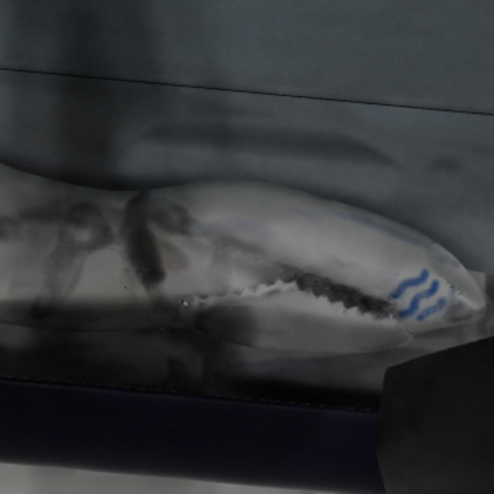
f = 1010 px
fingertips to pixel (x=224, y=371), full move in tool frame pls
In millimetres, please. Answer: right by 11, then down by 23, then forward by 34
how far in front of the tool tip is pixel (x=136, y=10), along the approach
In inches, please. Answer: 2.4
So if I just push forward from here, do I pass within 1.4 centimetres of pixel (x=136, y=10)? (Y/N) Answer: N.
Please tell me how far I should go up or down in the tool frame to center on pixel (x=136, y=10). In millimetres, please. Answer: up by 25
